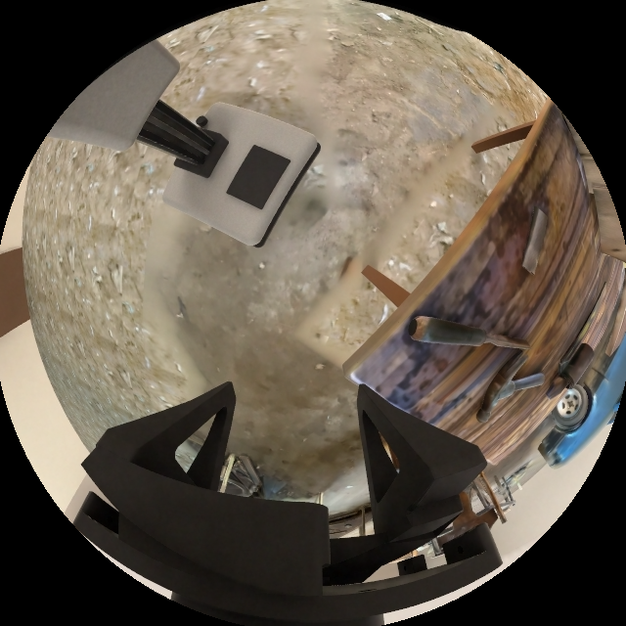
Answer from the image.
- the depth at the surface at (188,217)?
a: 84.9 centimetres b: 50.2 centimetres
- a
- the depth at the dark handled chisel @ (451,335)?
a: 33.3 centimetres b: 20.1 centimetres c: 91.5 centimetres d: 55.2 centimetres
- b
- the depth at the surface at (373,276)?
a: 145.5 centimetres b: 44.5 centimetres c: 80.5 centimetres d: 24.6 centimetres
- c
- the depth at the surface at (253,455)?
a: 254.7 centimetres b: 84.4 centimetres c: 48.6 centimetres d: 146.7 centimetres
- d
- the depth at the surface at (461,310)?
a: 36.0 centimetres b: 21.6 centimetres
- b
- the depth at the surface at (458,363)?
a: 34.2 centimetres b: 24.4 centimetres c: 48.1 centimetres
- b
